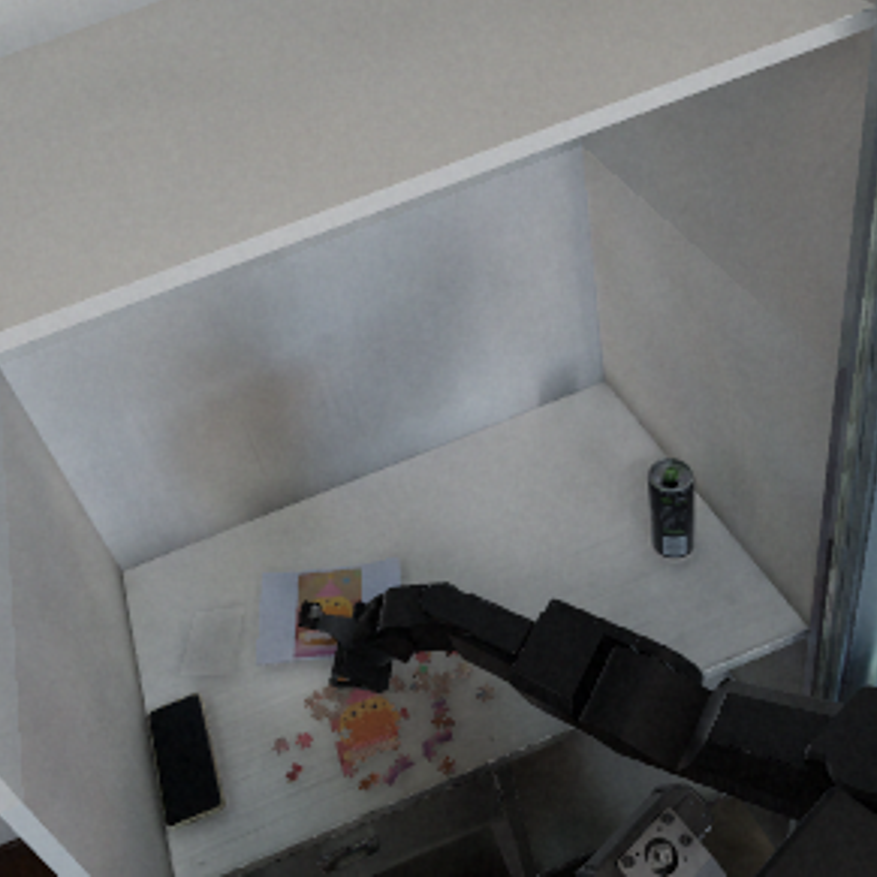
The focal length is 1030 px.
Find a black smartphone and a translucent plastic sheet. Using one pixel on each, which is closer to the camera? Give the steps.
Black smartphone: pixel (200, 788), depth ~ 130.8 cm
Translucent plastic sheet: pixel (221, 649), depth ~ 146.8 cm
Depths: 130.8 < 146.8
Closer: black smartphone
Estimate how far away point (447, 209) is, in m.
1.412
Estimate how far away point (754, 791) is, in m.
0.833
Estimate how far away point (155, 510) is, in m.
1.572
